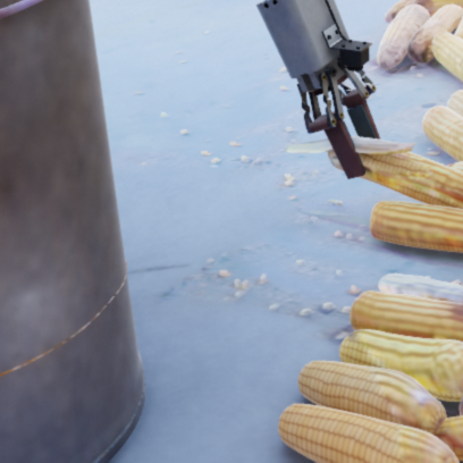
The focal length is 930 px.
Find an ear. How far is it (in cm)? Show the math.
Position in the image: (411, 182)
Endpoints: (421, 201), (436, 162)
Size in pixels = sqrt((436 - 421)^2 + (201 - 162)^2) = 42 px
True size ≈ 4.4 cm
Distance from the camera = focal length * true size / size in pixels = 930 * 4.4 / 42 = 97.4 cm
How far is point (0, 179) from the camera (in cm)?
55.8
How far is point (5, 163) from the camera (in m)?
0.557
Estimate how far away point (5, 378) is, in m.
0.612
